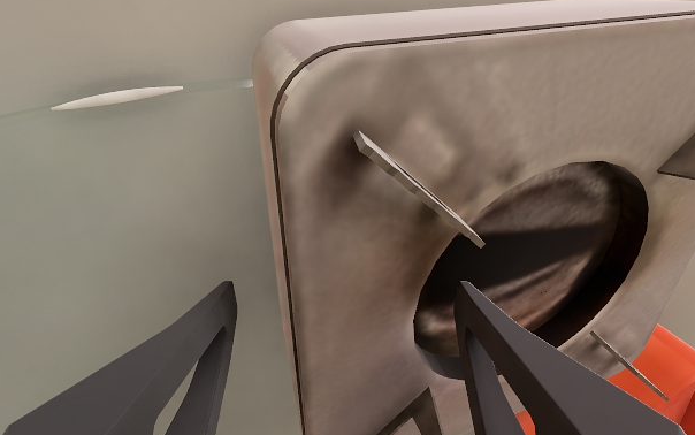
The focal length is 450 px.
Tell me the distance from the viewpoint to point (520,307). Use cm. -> 18.4cm
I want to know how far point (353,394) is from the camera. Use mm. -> 154mm
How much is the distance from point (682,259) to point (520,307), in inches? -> 2.7in
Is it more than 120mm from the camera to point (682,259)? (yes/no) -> yes
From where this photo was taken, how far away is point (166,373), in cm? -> 9.9cm
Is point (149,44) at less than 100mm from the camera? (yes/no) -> no
